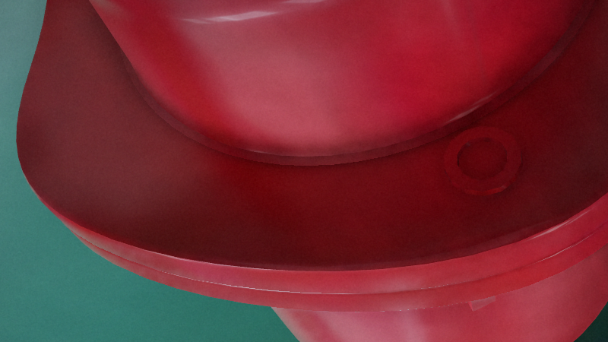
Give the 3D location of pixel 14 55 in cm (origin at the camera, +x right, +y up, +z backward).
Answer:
(-4.1, 1.6, -13.0)

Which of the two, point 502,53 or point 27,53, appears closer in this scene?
point 502,53

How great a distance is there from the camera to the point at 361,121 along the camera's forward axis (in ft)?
0.204

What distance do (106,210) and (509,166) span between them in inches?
1.15

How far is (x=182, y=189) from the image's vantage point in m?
0.068

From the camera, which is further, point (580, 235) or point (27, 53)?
point (27, 53)

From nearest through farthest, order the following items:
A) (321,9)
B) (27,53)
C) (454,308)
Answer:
(321,9) < (454,308) < (27,53)

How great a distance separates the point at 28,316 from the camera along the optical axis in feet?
0.611

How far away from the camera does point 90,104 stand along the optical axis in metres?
0.074

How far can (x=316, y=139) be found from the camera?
64mm

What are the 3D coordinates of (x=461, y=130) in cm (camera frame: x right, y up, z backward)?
(1.1, 0.3, -6.4)

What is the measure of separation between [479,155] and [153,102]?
0.026m

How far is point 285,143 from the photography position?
0.065 m

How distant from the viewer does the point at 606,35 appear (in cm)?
6.5

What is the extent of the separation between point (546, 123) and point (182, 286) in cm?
2.9

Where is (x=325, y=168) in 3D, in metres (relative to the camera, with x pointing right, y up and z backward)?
(0.002, 0.000, -0.065)

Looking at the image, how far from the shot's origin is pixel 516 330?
0.295ft

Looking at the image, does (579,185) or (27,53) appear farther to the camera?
(27,53)

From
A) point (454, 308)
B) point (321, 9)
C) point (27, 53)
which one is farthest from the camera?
point (27, 53)

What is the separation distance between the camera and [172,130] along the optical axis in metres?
0.071

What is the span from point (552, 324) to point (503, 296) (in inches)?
0.51

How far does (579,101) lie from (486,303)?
0.86 inches
